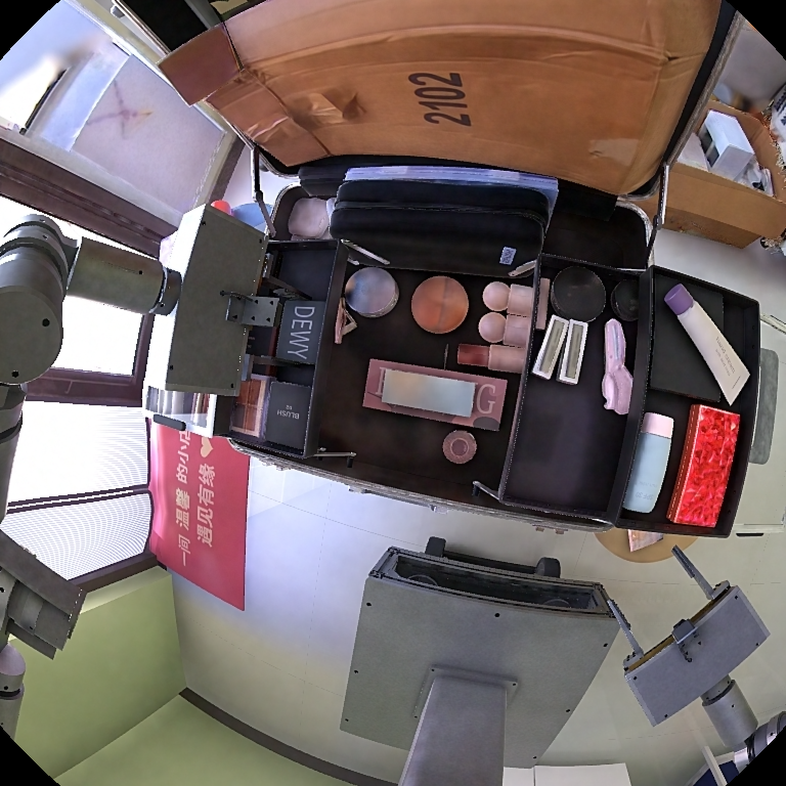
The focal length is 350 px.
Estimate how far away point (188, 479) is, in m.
1.244
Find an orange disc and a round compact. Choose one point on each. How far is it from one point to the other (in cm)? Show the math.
Orange disc: pixel (435, 309), depth: about 46.3 cm
Round compact: pixel (370, 285), depth: about 48.0 cm
Difference in the image plane: about 9.6 cm
Depth difference = 48.0 - 46.3 = 1.7 cm
Total distance = sqrt(difference in the image plane^2 + depth difference^2) = sqrt(9.6^2 + 1.7^2) = 9.7 cm
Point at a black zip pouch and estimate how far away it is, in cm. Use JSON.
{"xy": [508, 229], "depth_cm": 33.2}
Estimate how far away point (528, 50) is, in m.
0.163
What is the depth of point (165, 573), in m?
1.272
